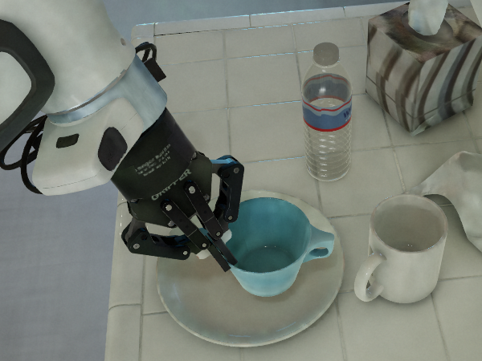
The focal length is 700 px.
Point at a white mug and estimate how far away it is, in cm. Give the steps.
Location: (419, 230)
Edge pixels: (391, 300), (417, 195)
Span in the image = √((417 − 391)² + (300 − 195)²) = 108 px
Real span ≈ 12.4 cm
Distance = focal length × real span / span in the image = 700 × 12.4 / 108 = 80.4 cm
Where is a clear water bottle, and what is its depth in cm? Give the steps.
Location: (324, 87)
Edge pixels: (303, 117), (351, 117)
Span in the image = 351 − 303 = 48 px
Real span ≈ 5.9 cm
Distance = focal length × real span / span in the image = 700 × 5.9 / 48 = 86.0 cm
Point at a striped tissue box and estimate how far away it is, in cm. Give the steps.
Location: (439, 71)
Edge pixels: (366, 67), (479, 71)
Span in the image = √((479 − 366)² + (71 − 67)²) = 113 px
Real span ≈ 15.5 cm
Distance = focal length × real span / span in the image = 700 × 15.5 / 113 = 96.0 cm
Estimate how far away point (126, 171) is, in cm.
56.7
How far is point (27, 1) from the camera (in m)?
0.466
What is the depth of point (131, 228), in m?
0.620
